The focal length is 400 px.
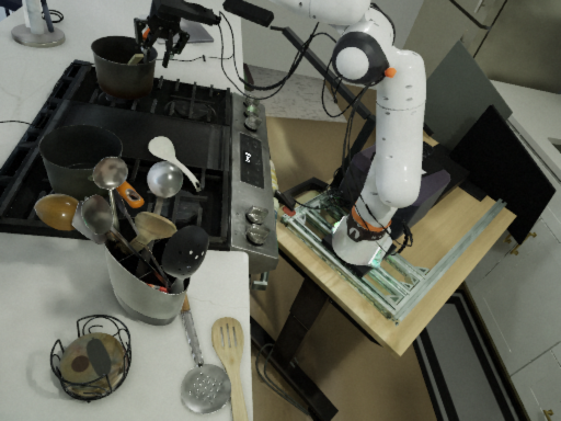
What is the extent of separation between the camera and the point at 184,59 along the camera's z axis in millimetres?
1625

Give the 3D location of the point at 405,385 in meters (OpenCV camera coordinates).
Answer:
(0.574, 0.799, 1.836)

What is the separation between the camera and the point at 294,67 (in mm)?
1014

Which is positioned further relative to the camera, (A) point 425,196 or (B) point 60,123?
(A) point 425,196

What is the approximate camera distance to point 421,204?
1.264 meters

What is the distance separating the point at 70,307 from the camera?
0.784 m

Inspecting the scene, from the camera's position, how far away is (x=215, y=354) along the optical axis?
30.84 inches

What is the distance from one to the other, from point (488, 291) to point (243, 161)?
1.529 meters

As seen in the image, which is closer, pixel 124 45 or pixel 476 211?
pixel 124 45

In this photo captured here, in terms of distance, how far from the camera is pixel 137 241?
725 mm

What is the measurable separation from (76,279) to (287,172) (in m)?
2.032

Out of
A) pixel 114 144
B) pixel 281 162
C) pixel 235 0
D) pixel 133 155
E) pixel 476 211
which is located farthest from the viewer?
pixel 281 162

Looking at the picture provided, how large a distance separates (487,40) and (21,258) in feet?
7.830

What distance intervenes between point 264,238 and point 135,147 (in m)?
0.457

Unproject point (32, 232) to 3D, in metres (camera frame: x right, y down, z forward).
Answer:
(-0.542, 0.049, 0.877)

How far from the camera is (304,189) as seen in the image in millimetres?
1478

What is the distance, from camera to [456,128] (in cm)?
193.3
